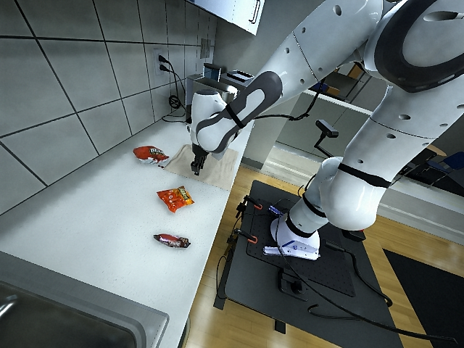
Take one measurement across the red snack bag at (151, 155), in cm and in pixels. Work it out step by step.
Real span ~ 8.9 cm
Endpoints: (151, 145), (151, 164)
Span in pixels = 164 - 145 = 19 px
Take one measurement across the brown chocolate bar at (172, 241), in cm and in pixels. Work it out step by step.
Real span ~ 11.6 cm
Endpoints: (153, 237), (189, 245)
Span in pixels = sqrt((189 - 153)**2 + (245 - 237)**2) = 37 px
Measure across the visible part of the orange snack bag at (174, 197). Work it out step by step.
Real span ~ 9.4 cm
Endpoints: (165, 202), (187, 191)
Span in pixels = sqrt((187 - 165)**2 + (202 - 191)**2) = 25 px
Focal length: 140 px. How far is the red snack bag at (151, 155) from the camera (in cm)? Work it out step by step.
Depth = focal length * real span / span in pixels = 140 * 8.9 / 19 = 65.6 cm
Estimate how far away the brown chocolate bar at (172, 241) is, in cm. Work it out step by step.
Depth = focal length * real span / span in pixels = 140 * 11.6 / 37 = 43.9 cm
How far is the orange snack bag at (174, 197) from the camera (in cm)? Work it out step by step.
Depth = focal length * real span / span in pixels = 140 * 9.4 / 25 = 52.6 cm
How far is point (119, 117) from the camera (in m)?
0.687
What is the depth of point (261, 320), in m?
1.030
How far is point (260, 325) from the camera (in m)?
1.014
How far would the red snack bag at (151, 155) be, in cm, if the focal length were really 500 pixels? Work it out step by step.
Depth = focal length * real span / span in pixels = 500 * 8.9 / 19 = 234.2 cm
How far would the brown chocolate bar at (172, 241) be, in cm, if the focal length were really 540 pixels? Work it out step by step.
Depth = focal length * real span / span in pixels = 540 * 11.6 / 37 = 169.3 cm
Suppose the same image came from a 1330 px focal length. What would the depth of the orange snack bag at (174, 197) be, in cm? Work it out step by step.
Depth = focal length * real span / span in pixels = 1330 * 9.4 / 25 = 500.1 cm
